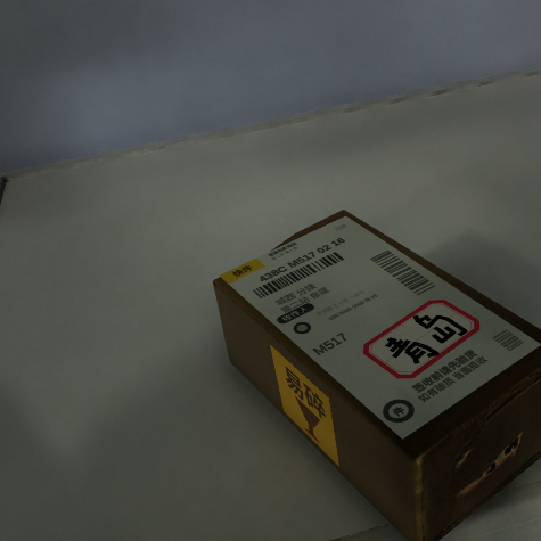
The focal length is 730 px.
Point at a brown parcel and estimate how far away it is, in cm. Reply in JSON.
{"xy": [423, 419], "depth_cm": 26.1}
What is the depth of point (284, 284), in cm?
33.2
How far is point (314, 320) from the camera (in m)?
0.31
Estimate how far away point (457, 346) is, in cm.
28.9
